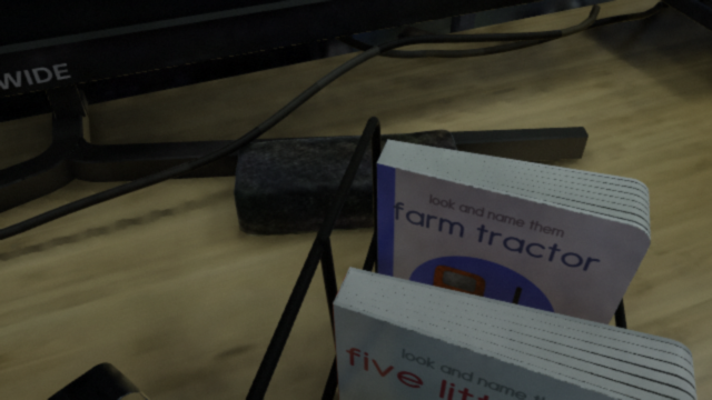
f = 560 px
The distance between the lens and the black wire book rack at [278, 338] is 0.131 metres.
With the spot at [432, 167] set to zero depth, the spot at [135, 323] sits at 0.078 metres.
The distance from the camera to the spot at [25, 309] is 0.273 metres.
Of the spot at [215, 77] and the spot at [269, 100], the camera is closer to the spot at [269, 100].
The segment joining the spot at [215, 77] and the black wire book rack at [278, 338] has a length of 0.864 metres.
